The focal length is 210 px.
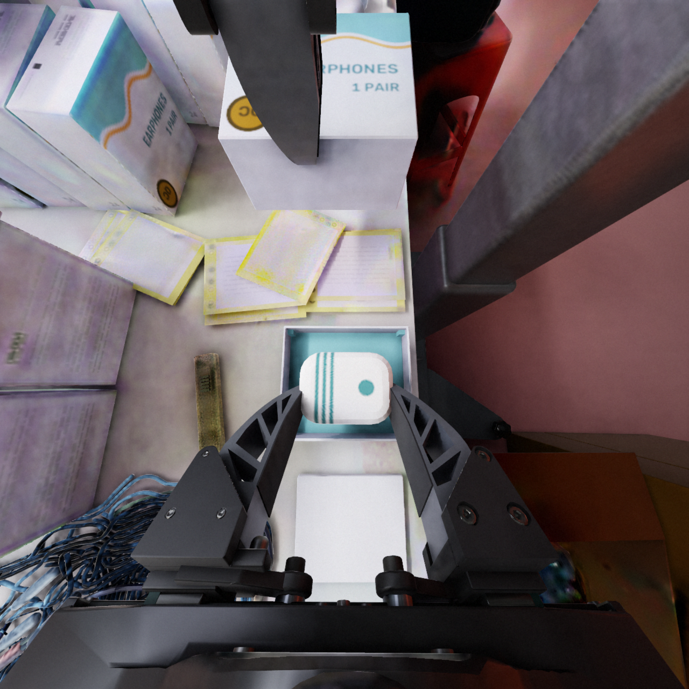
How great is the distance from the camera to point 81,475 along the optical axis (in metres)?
0.17

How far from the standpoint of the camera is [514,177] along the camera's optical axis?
7.65 inches

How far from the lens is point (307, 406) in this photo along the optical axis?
12.4cm

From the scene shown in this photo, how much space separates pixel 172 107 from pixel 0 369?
26.8 cm

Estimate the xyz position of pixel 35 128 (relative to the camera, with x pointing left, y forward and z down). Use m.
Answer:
(0.227, 0.153, -0.159)

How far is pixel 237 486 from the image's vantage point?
0.08 metres

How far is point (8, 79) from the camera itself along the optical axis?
14.5 centimetres

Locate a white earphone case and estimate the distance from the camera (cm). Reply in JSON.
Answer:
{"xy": [334, 381], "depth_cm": 12.6}

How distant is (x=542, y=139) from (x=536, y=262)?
135mm

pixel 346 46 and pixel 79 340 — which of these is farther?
pixel 79 340

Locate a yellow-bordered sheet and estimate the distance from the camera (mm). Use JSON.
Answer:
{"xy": [163, 254], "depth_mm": 214}

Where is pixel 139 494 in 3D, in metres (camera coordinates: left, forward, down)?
(0.173, 0.175, 0.127)

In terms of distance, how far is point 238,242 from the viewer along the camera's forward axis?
213 mm

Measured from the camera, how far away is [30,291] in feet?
0.46

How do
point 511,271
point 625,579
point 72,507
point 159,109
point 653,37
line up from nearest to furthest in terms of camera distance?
1. point 653,37
2. point 72,507
3. point 159,109
4. point 511,271
5. point 625,579

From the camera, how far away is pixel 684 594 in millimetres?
414

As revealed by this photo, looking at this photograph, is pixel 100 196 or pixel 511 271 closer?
pixel 100 196

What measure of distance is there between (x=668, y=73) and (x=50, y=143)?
15.62 inches

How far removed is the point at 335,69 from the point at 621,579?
3.393ft
